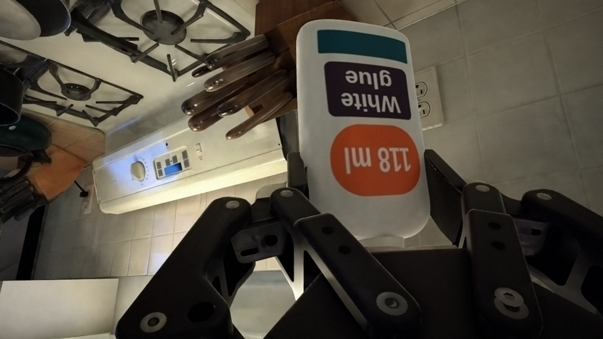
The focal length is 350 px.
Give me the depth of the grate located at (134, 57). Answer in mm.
758 mm
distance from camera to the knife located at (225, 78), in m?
0.395 m
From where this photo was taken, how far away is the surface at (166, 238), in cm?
100.2 cm
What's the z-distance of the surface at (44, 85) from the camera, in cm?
90.8 cm
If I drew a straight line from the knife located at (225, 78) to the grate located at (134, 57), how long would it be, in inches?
18.7 in
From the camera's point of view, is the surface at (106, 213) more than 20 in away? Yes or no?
yes
